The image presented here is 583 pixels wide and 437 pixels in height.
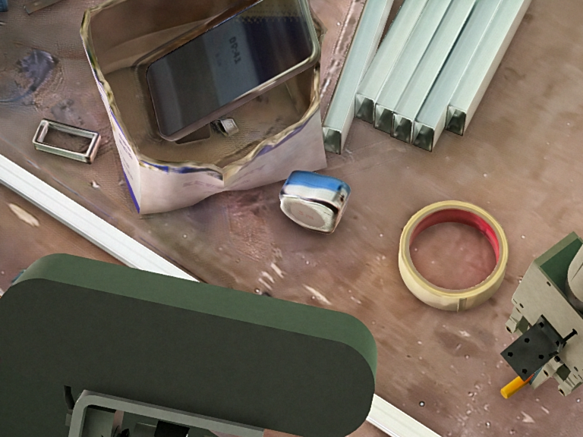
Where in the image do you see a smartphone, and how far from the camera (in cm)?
(252,37), 137.4 cm

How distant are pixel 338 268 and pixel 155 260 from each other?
155 millimetres

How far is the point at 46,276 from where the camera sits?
2.124 feet

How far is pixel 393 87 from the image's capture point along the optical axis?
1.404 meters

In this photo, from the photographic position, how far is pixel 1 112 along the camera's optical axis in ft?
4.742

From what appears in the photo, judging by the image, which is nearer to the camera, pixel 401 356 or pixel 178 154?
pixel 401 356

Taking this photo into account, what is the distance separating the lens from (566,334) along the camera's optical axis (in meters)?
1.149

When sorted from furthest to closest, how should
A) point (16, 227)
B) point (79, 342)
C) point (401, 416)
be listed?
point (16, 227) > point (401, 416) > point (79, 342)

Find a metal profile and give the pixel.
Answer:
(422, 29)

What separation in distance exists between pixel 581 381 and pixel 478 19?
1.306ft

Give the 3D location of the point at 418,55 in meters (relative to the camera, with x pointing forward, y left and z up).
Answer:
(1.420, -0.112, 0.144)

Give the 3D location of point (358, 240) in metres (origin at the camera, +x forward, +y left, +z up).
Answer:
(1.379, -0.058, -0.019)

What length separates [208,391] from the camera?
2.130ft

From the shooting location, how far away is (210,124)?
4.699 ft

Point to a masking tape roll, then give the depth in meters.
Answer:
(453, 301), 1.330 meters

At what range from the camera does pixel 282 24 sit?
1360 millimetres

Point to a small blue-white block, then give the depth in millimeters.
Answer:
[319, 212], 1343 millimeters

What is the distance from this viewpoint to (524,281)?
115.8 centimetres

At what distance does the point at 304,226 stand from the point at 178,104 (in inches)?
6.08

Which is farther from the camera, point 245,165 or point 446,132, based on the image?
point 446,132

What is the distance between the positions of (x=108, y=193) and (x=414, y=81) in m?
0.285

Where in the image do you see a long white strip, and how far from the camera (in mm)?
(142, 254), 1362 mm
